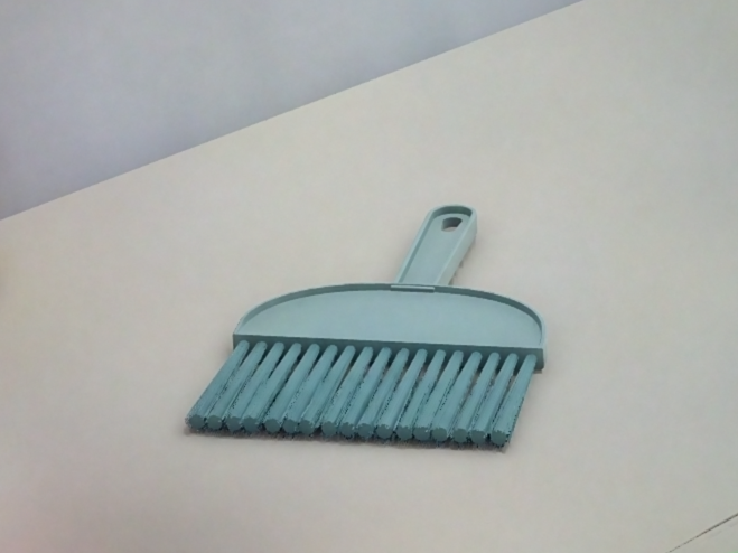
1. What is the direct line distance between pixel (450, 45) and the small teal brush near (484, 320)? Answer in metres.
~0.34 m
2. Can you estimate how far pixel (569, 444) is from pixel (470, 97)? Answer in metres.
~0.36 m
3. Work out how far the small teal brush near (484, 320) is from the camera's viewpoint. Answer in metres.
~1.24 m
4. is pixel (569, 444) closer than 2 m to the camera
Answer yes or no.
yes
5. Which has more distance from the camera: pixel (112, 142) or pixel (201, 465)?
pixel (112, 142)
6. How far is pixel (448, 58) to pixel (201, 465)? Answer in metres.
~0.42 m
